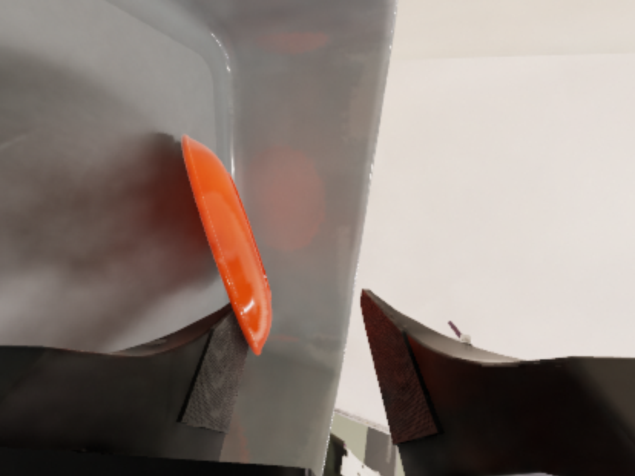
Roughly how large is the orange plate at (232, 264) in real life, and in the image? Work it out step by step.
True span ~ 11.5 cm
Edges: (199, 142), (265, 341)
Span in the image = sqrt((265 - 199)**2 + (341 - 142)**2) = 210 px
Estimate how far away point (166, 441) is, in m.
0.062
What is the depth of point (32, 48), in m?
0.100
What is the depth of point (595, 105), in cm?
41.8
